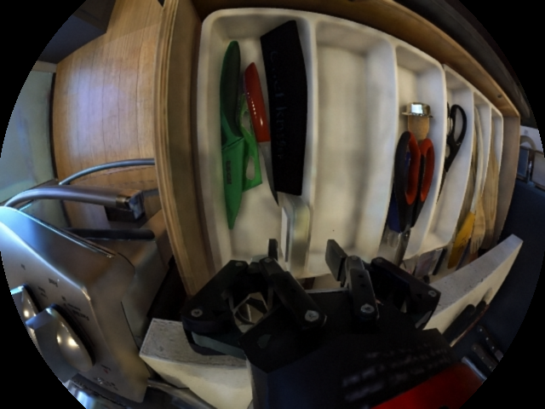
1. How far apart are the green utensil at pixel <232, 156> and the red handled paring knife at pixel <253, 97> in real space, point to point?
2.5 inches.
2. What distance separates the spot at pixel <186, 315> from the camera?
2.6 inches.
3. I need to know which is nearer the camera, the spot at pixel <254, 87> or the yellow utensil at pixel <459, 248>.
The spot at pixel <254, 87>.
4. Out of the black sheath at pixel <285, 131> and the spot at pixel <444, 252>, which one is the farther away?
The spot at pixel <444, 252>.
